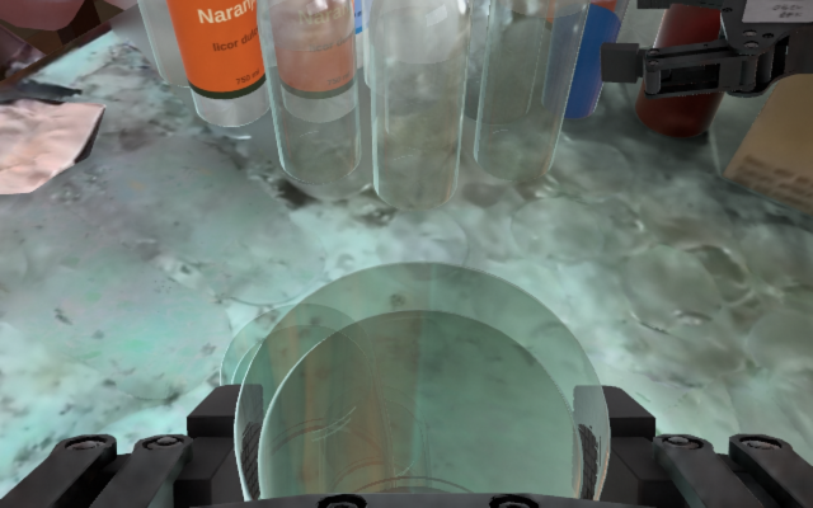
From the viewpoint of this photo, the glass bottle near x=323, y=93 is 525 millimetres away.
The lateral shift required before the jaws line up with the glass bottle near x=323, y=93 is 64 millimetres left.
